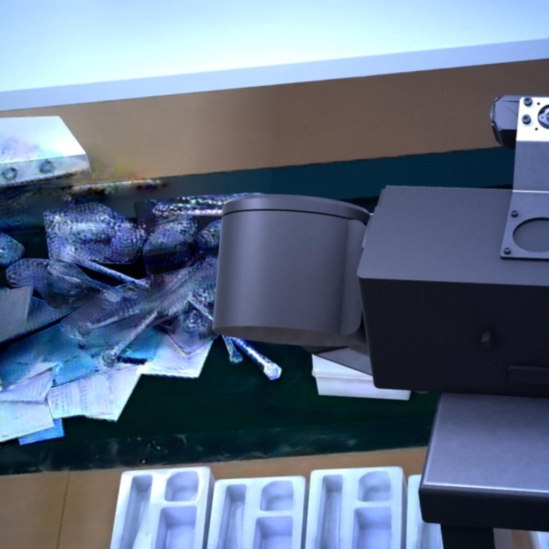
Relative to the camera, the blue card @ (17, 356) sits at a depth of 2.30 meters.
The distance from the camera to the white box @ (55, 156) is 2.52 meters.
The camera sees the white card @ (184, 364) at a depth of 2.25 meters.
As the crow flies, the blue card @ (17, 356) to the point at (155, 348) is 0.17 meters.
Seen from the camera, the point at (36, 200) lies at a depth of 2.53 meters.
